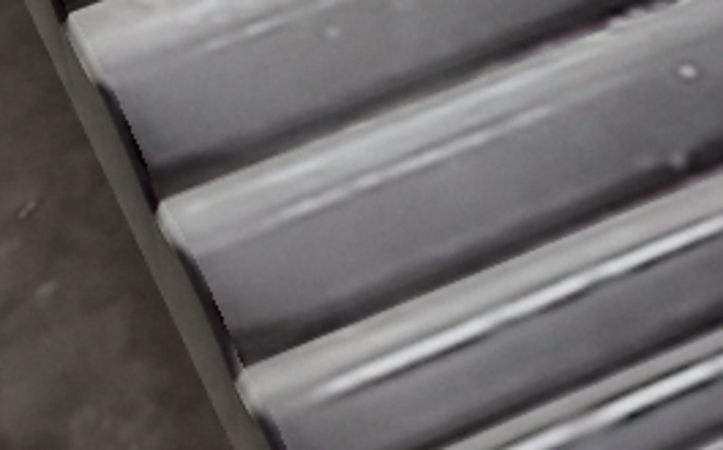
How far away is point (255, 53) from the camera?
0.451 feet

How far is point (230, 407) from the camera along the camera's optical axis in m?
0.132

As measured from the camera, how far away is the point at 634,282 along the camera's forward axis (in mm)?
127

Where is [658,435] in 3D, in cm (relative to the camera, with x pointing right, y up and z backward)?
(2.0, -1.4, -12.1)

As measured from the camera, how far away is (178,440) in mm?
228

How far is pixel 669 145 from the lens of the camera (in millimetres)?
134

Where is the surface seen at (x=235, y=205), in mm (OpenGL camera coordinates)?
(-9, 1, -130)

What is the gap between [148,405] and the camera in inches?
9.10

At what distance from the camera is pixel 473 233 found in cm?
13.0

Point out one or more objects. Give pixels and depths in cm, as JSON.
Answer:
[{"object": "grey grooved anvil", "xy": [336, 394], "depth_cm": 12.2}]

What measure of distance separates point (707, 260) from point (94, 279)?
5.09 inches

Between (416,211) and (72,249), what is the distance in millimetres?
123

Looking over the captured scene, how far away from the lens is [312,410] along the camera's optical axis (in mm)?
121
